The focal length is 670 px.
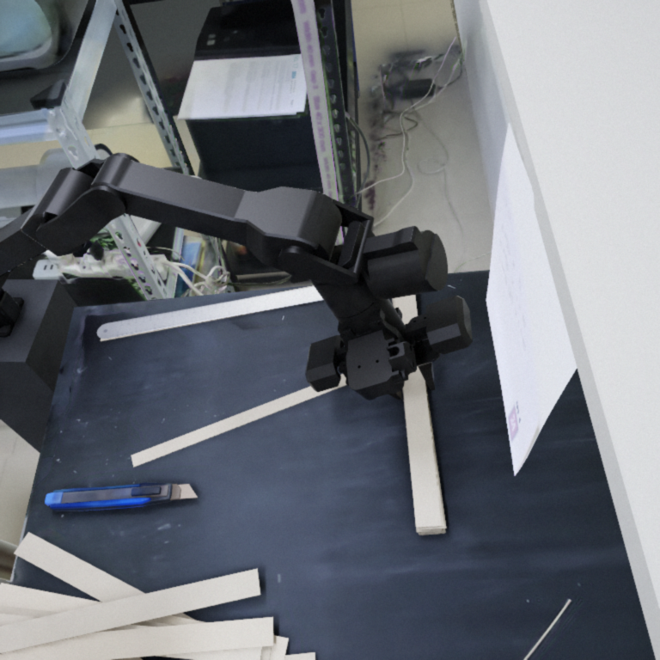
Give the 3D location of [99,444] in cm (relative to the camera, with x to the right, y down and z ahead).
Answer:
(-28.0, 13.9, 81.4)

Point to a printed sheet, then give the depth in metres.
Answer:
(262, 96), 1.595 metres

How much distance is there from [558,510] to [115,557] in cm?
47.8

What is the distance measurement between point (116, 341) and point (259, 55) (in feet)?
3.55

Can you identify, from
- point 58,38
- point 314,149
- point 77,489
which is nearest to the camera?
point 77,489

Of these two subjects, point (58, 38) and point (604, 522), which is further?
point (58, 38)

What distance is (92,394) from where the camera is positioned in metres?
0.86

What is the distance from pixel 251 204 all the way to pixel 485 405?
1.198 feet

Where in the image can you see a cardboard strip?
(425, 473)

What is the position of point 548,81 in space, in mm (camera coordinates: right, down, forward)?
(108, -123, 333)

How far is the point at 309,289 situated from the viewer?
2.968ft

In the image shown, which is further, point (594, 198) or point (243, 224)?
point (243, 224)

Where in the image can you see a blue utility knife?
(80, 504)

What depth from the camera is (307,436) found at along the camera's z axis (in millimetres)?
788

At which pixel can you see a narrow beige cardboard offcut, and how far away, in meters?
[238,421], 0.807 meters

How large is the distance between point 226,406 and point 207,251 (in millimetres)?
933

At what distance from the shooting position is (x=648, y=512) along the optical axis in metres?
0.21

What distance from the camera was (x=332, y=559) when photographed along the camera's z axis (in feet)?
2.31

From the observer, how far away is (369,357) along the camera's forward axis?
26.32 inches

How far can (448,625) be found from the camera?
657 mm

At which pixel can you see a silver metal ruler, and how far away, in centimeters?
(276, 300), 90.1 centimeters

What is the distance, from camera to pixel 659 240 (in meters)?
0.27
